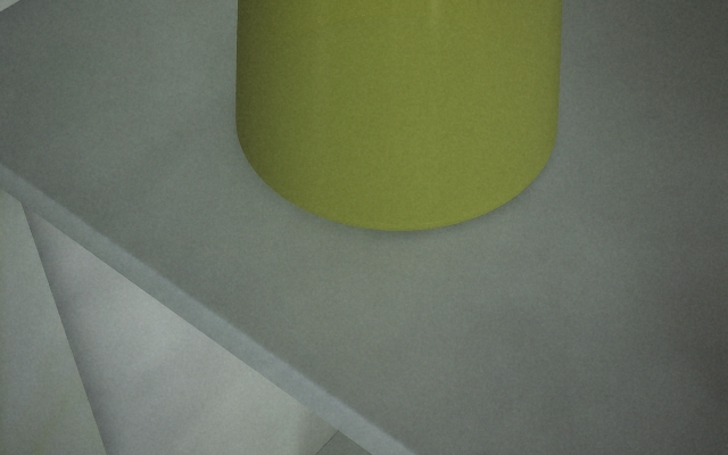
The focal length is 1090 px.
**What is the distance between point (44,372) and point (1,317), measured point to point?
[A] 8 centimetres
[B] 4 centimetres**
B

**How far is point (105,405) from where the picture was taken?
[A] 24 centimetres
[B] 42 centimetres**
B

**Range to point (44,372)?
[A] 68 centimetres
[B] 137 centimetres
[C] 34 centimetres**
C

